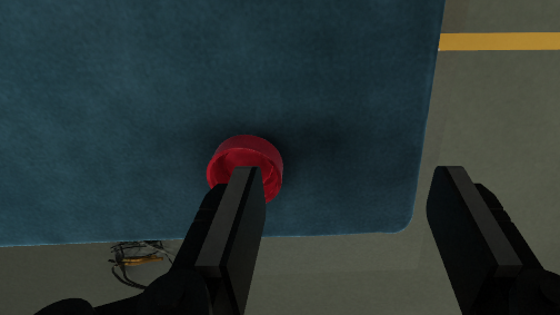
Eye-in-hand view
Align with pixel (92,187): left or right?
Left
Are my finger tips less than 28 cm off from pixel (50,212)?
Yep
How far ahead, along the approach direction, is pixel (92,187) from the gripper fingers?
Approximately 4.3 cm
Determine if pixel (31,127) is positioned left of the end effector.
Yep
